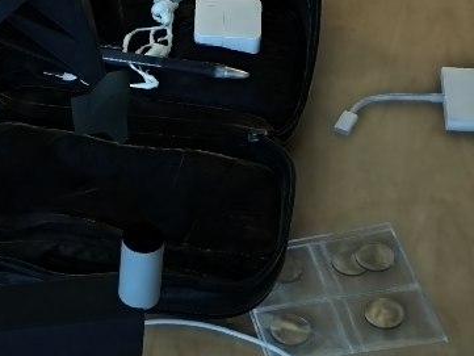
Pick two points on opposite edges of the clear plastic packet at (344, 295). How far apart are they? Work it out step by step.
Actual size ≈ 10.8 cm
Edges: (249, 313), (418, 282)
Apparent size = √((418 - 249)² + (313 - 282)²) = 172 px
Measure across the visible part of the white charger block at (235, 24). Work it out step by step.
Actual size ≈ 4.4 cm
Edges: (194, 21), (261, 26)
Apparent size = √((261 - 194)² + (26 - 21)²) = 67 px
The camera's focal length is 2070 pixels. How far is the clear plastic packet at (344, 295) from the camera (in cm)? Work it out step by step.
Distance = focal length × actual size / apparent size = 2070 × 10.8 / 172 = 130.0 cm
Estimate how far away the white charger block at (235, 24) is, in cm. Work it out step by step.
Distance = focal length × actual size / apparent size = 2070 × 4.4 / 67 = 135.9 cm
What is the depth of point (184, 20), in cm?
141.2
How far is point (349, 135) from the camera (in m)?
1.358
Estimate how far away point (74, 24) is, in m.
1.202
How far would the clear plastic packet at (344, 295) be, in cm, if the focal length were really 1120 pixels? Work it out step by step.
Distance = focal length × actual size / apparent size = 1120 × 10.8 / 172 = 70.3 cm
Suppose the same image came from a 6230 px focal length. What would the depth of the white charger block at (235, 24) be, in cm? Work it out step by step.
Distance = focal length × actual size / apparent size = 6230 × 4.4 / 67 = 409.1 cm
